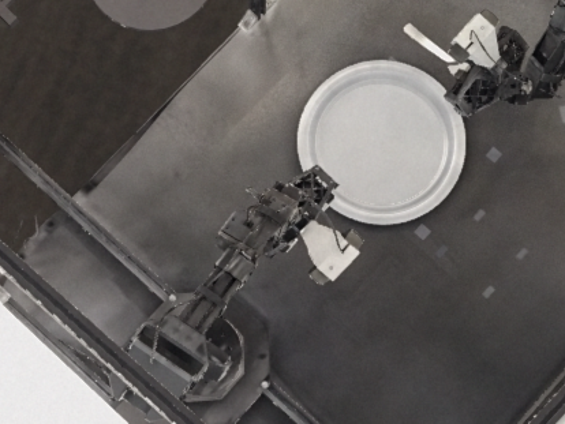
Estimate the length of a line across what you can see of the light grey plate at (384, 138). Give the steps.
Real size ≈ 26.1 cm
Edge pixels: (332, 76), (433, 207)
Size in the image = √((433 − 332)² + (207 − 76)²) = 165 px
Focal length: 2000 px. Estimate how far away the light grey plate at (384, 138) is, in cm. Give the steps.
Distance from the camera = focal length × real size ÷ size in the image = 2000 × 26.1 ÷ 165 = 316.4 cm
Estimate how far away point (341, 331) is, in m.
3.07
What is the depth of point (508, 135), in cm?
315.8
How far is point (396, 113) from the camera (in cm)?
315.9
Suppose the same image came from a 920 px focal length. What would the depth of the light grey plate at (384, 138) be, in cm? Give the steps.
Distance from the camera = focal length × real size ÷ size in the image = 920 × 26.1 ÷ 165 = 145.5 cm
